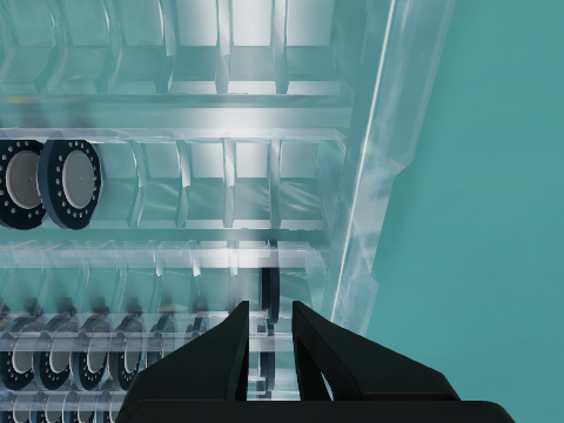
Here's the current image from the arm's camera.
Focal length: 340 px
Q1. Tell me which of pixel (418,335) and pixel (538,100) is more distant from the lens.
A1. Pixel (418,335), by depth.

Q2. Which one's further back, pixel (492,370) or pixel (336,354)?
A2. Pixel (492,370) is farther.

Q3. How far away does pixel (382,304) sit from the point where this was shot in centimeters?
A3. It's about 20.9 cm away.

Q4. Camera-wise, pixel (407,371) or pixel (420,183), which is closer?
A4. It's pixel (407,371).

